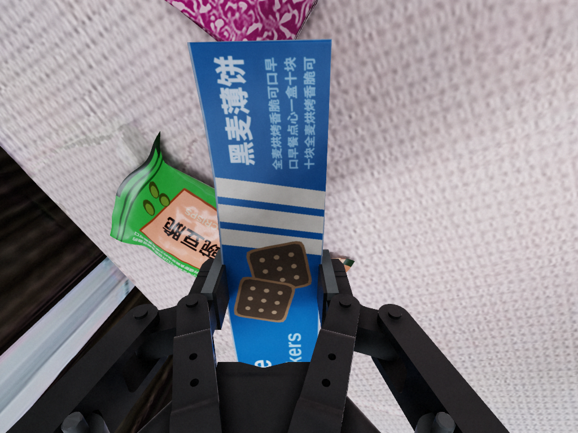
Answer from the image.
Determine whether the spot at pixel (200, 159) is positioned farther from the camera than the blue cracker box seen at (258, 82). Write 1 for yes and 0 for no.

1

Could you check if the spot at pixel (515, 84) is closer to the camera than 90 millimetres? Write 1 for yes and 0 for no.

0

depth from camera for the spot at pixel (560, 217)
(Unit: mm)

214 millimetres

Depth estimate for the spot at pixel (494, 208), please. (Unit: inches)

8.7 inches

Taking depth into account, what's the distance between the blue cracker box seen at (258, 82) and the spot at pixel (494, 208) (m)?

0.202 metres

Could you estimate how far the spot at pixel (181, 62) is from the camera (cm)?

21.0 centimetres

